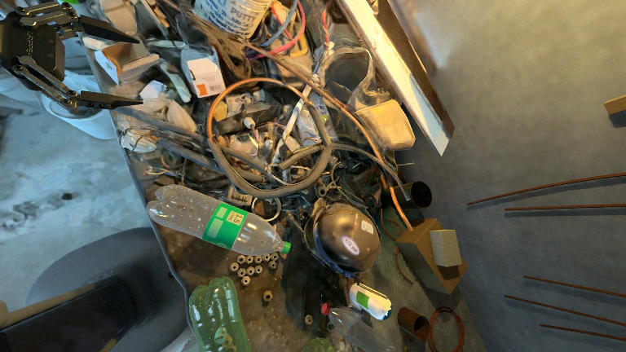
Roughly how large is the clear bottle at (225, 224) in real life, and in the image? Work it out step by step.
Actual size ~ 31.5 cm
Endpoints: (157, 200), (284, 246)
Size in the image = sqrt((284 - 157)**2 + (246 - 200)**2) = 135 px
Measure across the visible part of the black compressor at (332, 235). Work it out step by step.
Actual size ~ 18.3 cm
Endpoints: (306, 222), (370, 254)
Size in the image = sqrt((370 - 306)**2 + (254 - 222)**2) = 72 px
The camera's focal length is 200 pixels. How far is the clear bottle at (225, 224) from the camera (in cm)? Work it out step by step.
Distance = focal length * actual size / size in the image = 200 * 31.5 / 135 = 46.7 cm
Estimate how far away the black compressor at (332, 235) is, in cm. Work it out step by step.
Distance = focal length * actual size / size in the image = 200 * 18.3 / 72 = 50.8 cm
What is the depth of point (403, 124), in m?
0.547
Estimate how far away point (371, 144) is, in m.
0.536
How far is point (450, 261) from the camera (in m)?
0.644
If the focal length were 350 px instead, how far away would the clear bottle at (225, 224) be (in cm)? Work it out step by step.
Distance = focal length * actual size / size in the image = 350 * 31.5 / 135 = 81.7 cm
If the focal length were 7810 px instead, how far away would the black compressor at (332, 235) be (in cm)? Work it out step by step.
Distance = focal length * actual size / size in the image = 7810 * 18.3 / 72 = 1985.0 cm
